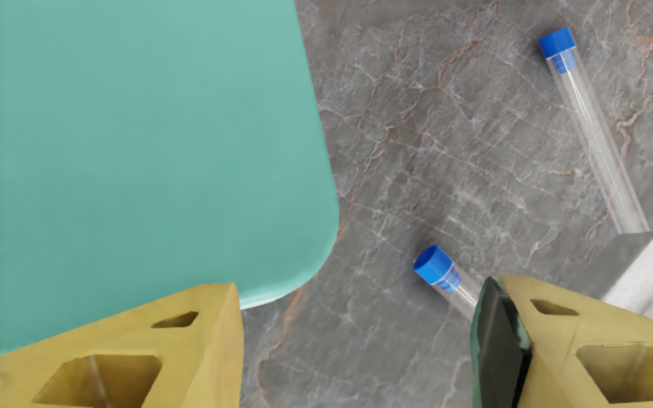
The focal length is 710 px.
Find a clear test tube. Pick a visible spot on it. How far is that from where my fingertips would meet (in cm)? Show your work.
Where the fingertips would meet: at (359, 306), depth: about 10.5 cm
Clear test tube: at (454, 291), depth: about 31.5 cm
Ahead = object depth - fingertip depth = 31.5 - 10.5 = 21.0 cm
Right of the fingertips: about 5.2 cm
Down from the fingertips: about 2.4 cm
Distance = sqrt(ahead^2 + right^2 + down^2) = sqrt(21.0^2 + 5.2^2 + 2.4^2) = 21.8 cm
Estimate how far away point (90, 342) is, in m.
0.083
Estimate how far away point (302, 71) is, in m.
0.161
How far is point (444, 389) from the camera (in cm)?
32.6
